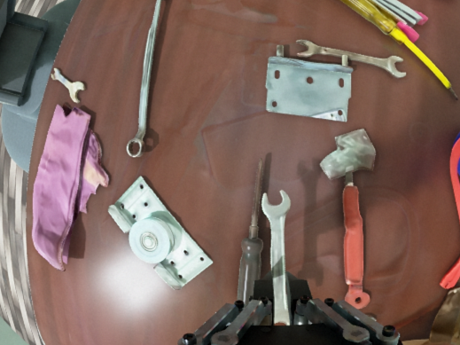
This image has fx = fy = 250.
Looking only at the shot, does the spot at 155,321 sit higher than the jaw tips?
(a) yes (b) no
b
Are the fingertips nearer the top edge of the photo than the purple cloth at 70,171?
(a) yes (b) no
b
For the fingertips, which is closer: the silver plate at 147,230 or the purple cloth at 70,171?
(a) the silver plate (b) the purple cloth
a
